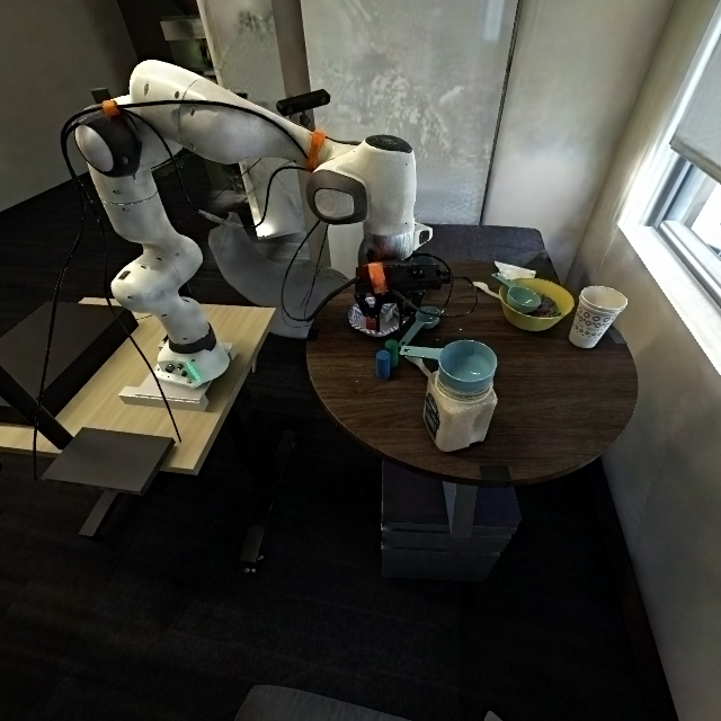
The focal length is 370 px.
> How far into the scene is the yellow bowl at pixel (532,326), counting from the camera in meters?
0.89
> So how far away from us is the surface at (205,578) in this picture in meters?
1.53
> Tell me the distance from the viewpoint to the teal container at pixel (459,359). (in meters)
0.65
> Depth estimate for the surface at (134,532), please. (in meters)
1.68
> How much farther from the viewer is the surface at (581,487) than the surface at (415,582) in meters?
0.26
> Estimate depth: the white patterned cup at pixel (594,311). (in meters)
0.79
